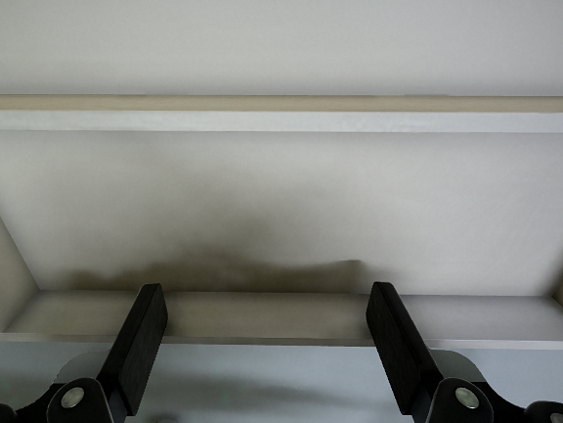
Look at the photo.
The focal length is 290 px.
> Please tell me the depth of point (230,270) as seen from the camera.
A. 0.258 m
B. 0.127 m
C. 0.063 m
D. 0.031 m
B
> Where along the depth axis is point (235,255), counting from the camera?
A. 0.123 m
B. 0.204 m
A
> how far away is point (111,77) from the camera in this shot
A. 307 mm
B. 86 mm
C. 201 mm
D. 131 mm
B
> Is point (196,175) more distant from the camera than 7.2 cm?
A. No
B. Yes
B
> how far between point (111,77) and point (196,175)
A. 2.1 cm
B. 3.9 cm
B
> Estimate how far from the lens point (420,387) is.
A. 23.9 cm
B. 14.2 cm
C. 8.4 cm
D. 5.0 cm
C
